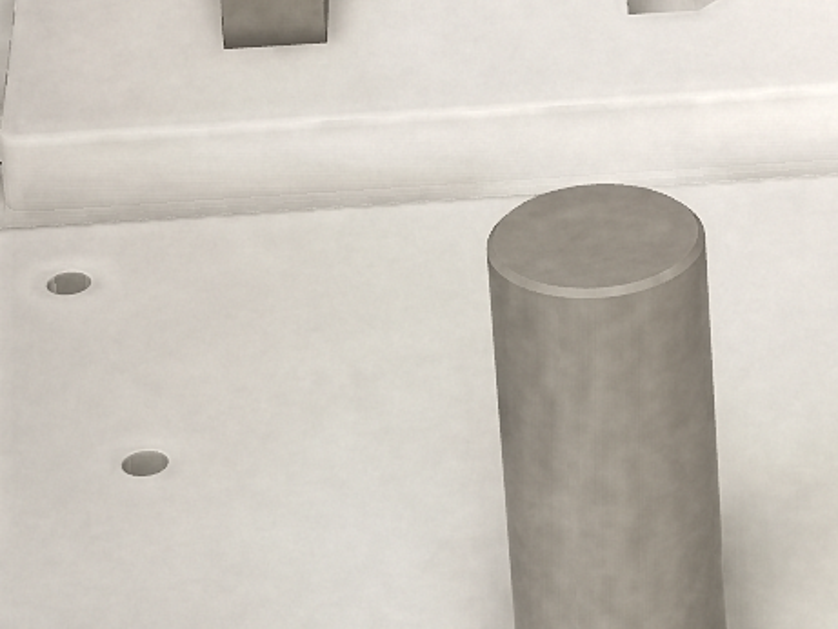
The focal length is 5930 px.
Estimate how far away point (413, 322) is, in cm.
49.9
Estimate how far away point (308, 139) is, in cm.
53.2
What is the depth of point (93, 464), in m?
0.481
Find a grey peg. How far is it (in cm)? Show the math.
Pixel: (575, 313)
Edges: (498, 414), (714, 403)
Span in the image = √((714 − 498)² + (414 − 403)²) = 216 px
Actual span ≈ 1.6 cm
Distance = focal length × actual span ÷ span in the image = 5930 × 1.6 ÷ 216 = 43.9 cm
